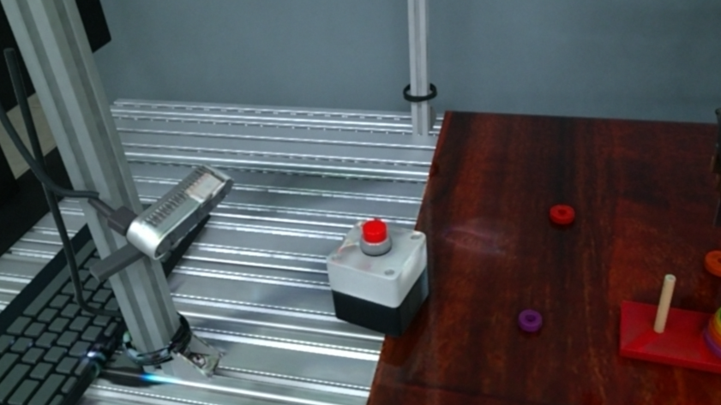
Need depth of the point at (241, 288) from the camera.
68.0 centimetres

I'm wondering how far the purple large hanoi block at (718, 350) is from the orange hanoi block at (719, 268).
11.9 centimetres

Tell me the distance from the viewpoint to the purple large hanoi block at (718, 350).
54.0 centimetres

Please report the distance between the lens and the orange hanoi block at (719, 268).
63.1 centimetres

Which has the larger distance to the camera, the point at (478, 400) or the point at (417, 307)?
The point at (417, 307)

